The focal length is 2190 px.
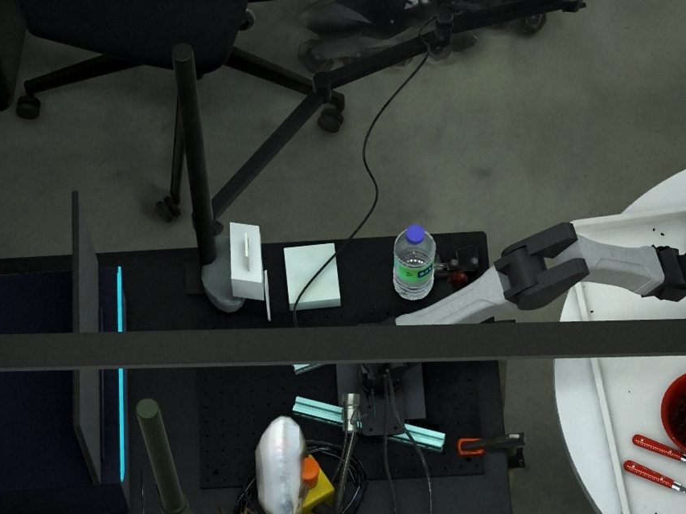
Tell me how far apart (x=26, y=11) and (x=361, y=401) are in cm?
124.8

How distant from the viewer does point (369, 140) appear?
15.586 feet

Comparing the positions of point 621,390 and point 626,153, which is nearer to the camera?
point 621,390

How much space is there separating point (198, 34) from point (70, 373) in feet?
3.431

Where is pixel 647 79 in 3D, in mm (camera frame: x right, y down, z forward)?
(671, -390, 4806)

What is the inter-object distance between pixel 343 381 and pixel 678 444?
559mm

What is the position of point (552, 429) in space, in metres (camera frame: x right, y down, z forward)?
(0.424, 0.350, 4.436)

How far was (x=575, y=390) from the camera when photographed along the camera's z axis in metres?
3.694

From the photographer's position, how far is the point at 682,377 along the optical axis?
142.97 inches

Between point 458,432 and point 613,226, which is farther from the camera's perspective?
point 613,226

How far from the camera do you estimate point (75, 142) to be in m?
4.764

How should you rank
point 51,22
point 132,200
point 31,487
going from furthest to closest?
point 132,200 → point 51,22 → point 31,487

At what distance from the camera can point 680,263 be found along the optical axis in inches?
137.41

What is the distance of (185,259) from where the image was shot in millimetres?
3706

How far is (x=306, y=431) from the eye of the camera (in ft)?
11.659

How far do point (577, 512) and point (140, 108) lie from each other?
4.314ft

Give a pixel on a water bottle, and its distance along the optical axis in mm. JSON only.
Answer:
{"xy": [421, 277], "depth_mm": 3582}

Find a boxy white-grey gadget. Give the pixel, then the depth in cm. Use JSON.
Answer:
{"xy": [242, 275], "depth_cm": 352.7}

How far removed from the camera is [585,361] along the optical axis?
146.36 inches
